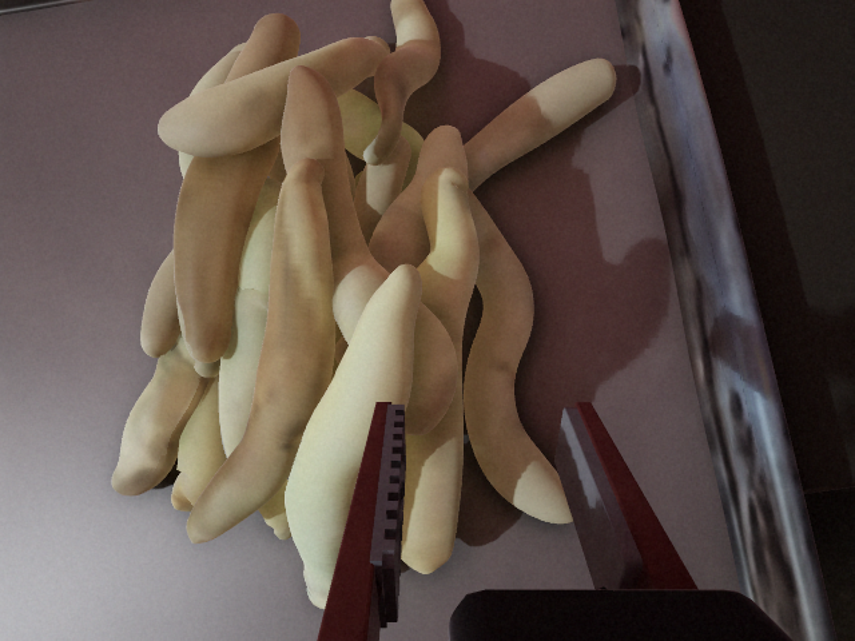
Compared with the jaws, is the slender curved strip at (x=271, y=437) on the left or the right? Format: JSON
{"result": "left"}
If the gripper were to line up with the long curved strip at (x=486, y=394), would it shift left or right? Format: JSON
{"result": "right"}
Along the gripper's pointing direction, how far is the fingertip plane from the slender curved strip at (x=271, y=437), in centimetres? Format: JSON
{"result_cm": 4.2}
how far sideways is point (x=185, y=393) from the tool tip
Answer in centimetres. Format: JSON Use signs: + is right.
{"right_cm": -12.4}
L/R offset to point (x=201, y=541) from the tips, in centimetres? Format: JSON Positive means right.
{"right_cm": -10.5}
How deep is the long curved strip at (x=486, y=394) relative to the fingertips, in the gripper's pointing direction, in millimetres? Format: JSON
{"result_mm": 75}
